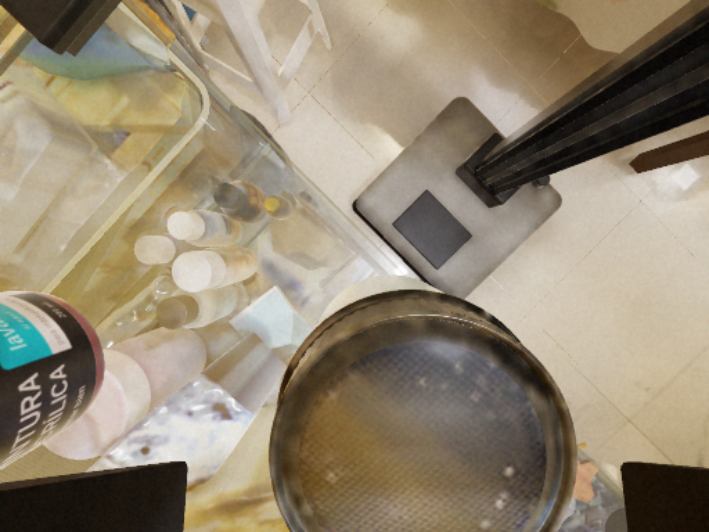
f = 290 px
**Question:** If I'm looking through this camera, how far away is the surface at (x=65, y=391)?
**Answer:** 0.119 m.

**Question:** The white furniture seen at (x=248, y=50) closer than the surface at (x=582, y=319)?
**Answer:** Yes.

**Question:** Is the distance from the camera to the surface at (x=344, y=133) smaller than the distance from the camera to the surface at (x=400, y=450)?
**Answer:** No.

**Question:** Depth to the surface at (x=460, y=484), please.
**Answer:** 0.063 m.

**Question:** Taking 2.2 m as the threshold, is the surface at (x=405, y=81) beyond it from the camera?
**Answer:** No.

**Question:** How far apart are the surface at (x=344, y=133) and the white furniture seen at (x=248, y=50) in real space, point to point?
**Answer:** 0.420 m.

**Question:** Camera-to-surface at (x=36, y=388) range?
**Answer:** 0.108 m.

